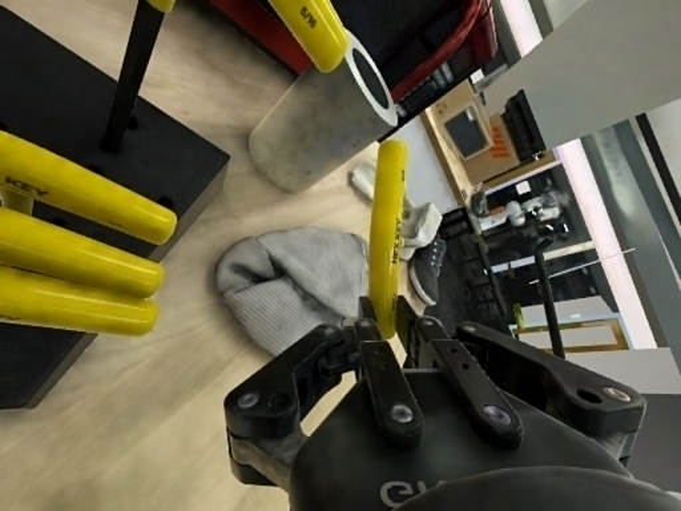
Between the dark grey shoe at (432, 254) and the thinnest small hex key at (97, 305), the more distant from the lens is the dark grey shoe.
The camera is separated from the point at (265, 493) by 8 inches.
Of the thickest small hex key at (68, 180) and the grey cylinder at (326, 121), the lower depth value goes to the thickest small hex key.
Out of the point at (272, 478) and the point at (302, 153), the one further from the camera is the point at (302, 153).
Along the camera's viewing axis, the point at (61, 254) is 3 inches out.
Ranking the point at (188, 153) and the point at (580, 406) by depth, the farther comes out as the point at (188, 153).
